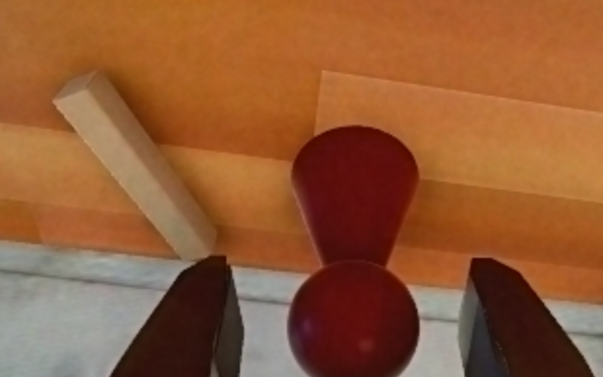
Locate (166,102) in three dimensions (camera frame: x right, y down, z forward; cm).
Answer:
(-3.6, -2.3, 15.4)

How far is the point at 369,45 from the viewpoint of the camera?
138 mm

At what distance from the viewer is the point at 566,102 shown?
0.142m

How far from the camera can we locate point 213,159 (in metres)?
0.165

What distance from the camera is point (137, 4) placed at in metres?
0.138

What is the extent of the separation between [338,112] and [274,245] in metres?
0.057

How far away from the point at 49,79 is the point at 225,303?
0.085 metres

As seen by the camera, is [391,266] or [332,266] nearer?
[332,266]

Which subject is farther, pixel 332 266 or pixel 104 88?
pixel 104 88

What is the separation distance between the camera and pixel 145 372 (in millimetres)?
95

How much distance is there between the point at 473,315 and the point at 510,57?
0.069 m

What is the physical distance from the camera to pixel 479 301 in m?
0.103

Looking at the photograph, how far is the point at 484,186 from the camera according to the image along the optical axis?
0.162 meters

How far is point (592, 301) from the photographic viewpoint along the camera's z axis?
19.1 cm

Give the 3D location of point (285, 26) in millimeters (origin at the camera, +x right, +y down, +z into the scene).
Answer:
(-3, -39, 138)

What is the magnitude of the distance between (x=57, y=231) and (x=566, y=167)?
0.169 meters

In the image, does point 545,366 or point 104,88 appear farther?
point 104,88
